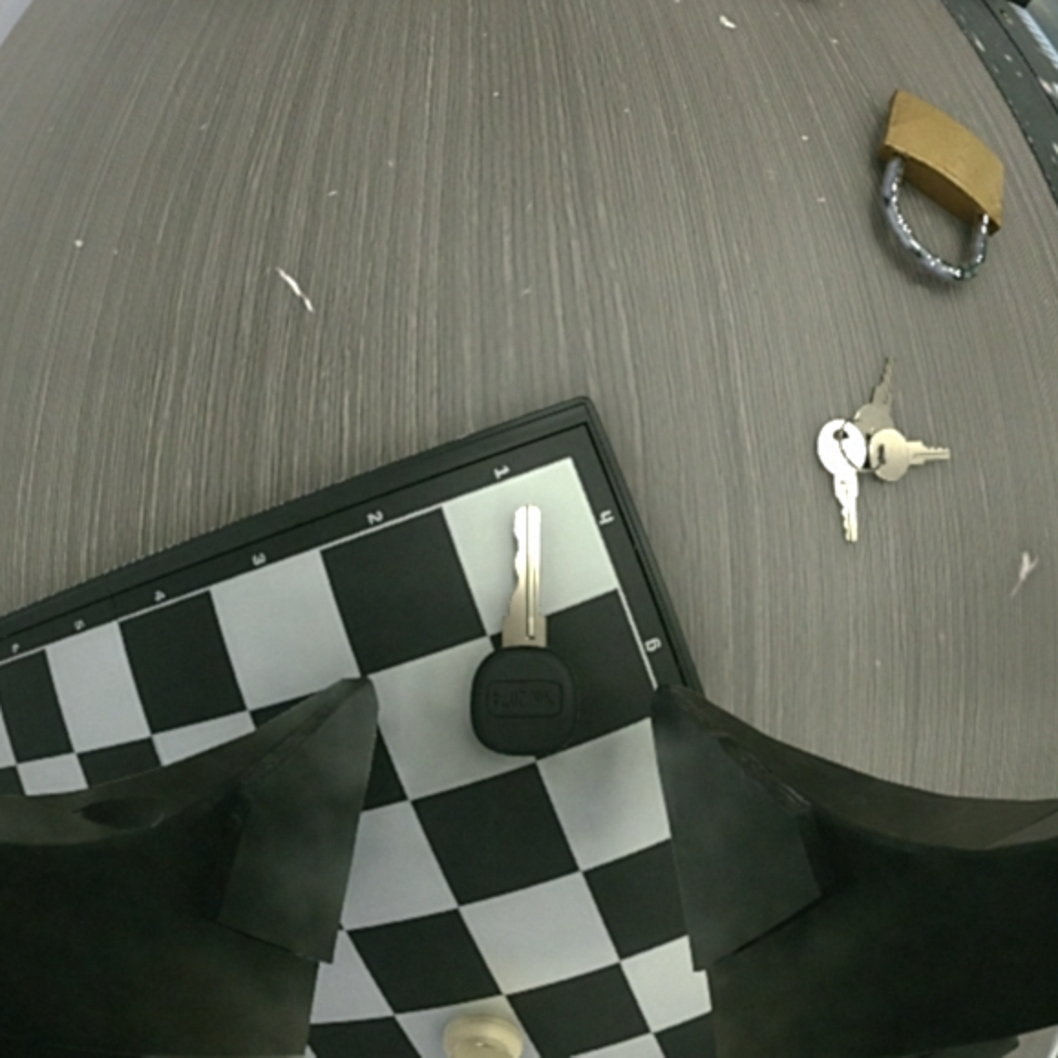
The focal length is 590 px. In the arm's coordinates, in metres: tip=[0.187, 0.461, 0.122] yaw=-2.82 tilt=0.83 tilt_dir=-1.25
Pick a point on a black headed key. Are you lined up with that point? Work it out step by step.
Black headed key: at (518, 678)
Going straight down, the gripper lands at: (515, 664)
Gap right in the picture ≈ 0.001 m
Gap up in the picture ≈ -0.004 m
Picture right, in the arm's axes = (cos(yaw), sin(yaw)) = (cos(-2.82), sin(-2.82)) = (-0.949, -0.316)
Picture up, in the arm's axes = (-sin(yaw), cos(yaw)) = (0.316, -0.949)
Move = gap right * picture right + gap up * picture up = 0.001 * (-0.949, -0.316) + (-0.004) * (0.316, -0.949) = (-0.002, 0.003) m
Goal = tip + move = (0.187, 0.461) + (-0.002, 0.003) = (0.185, 0.464) m
Distance to move = sqrt((-0.002)^2 + 0.003^2) = 0.004 m
Lined up (within 0.02 m)? 0.004 < 0.02, so yes
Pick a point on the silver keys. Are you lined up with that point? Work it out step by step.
Silver keys: at (848, 452)
Going straight down, the gripper lands at: (515, 664)
Gap right in the picture ≈ 0.109 m
Gap up in the picture ≈ 0.059 m
Picture right, in the arm's axes = (cos(yaw), sin(yaw)) = (cos(-2.82), sin(-2.82)) = (-0.949, -0.316)
Picture up, in the arm's axes = (-sin(yaw), cos(yaw)) = (0.316, -0.949)
Move = gap right * picture right + gap up * picture up = 0.109 * (-0.949, -0.316) + 0.059 * (0.316, -0.949) = (-0.085, -0.090) m
Goal = tip + move = (0.187, 0.461) + (-0.085, -0.090) = (0.102, 0.371) m
Distance to move = sqrt((-0.085)^2 + (-0.090)^2) = 0.124 m
Lined up (within 0.02 m)? 0.124 >= 0.02, so no
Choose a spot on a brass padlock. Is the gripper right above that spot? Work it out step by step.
Brass padlock: at (929, 152)
Going straight down, the gripper lands at: (515, 664)
Gap right in the picture ≈ 0.178 m
Gap up in the picture ≈ 0.188 m
Picture right, in the arm's axes = (cos(yaw), sin(yaw)) = (cos(-2.82), sin(-2.82)) = (-0.949, -0.316)
Picture up, in the arm's axes = (-sin(yaw), cos(yaw)) = (0.316, -0.949)
Move = gap right * picture right + gap up * picture up = 0.178 * (-0.949, -0.316) + 0.188 * (0.316, -0.949) = (-0.110, -0.235) m
Goal = tip + move = (0.187, 0.461) + (-0.110, -0.235) = (0.077, 0.226) m
Distance to move = sqrt((-0.110)^2 + (-0.235)^2) = 0.259 m
Lined up (within 0.02 m)? 0.259 >= 0.02, so no
